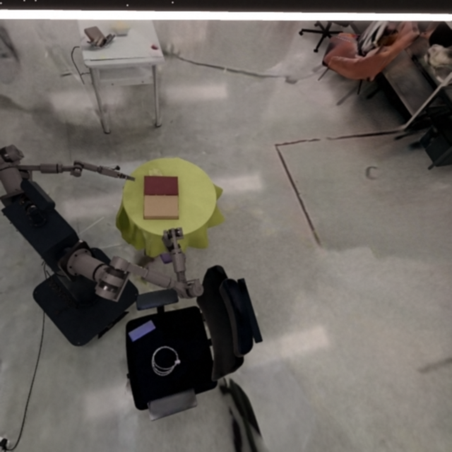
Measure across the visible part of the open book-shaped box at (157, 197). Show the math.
Real span ≈ 21.2 cm
Endpoints: (144, 197), (177, 197)
Apparent span = 177 − 144 = 33 px
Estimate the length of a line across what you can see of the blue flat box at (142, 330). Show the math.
Real span ≈ 15.2 cm
Endpoints: (130, 337), (153, 324)
Apparent span = √((153 − 130)² + (337 − 324)²) = 26 px
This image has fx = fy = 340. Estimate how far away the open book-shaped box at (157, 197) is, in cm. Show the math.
Distance from the camera = focal length × real span ÷ apparent span = 340 × 21.2 ÷ 33 = 218.4 cm
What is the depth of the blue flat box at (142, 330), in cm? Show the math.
Distance from the camera = focal length × real span ÷ apparent span = 340 × 15.2 ÷ 26 = 198.8 cm
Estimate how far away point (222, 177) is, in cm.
325.7
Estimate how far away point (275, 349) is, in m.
2.581
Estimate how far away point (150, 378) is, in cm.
192.8
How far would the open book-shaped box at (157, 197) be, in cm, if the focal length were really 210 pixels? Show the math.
Distance from the camera = focal length × real span ÷ apparent span = 210 × 21.2 ÷ 33 = 134.9 cm
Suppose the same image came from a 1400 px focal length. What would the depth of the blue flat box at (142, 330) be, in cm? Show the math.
Distance from the camera = focal length × real span ÷ apparent span = 1400 × 15.2 ÷ 26 = 818.5 cm
